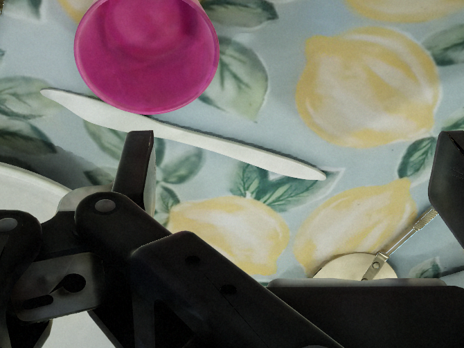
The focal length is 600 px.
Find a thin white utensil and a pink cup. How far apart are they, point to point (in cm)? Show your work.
Thin white utensil: at (100, 113), depth ≈ 29.8 cm
Pink cup: at (172, 53), depth ≈ 27.7 cm
Gap across the image ≈ 4.5 cm
Depth gap = 29.8 - 27.7 = 2.1 cm
Total distance = √(gap across the image² + depth gap²) = √(4.5² + 2.1²) = 5.0 cm
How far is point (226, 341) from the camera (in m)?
0.083
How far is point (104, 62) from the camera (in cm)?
26.4
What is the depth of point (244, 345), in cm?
8.0
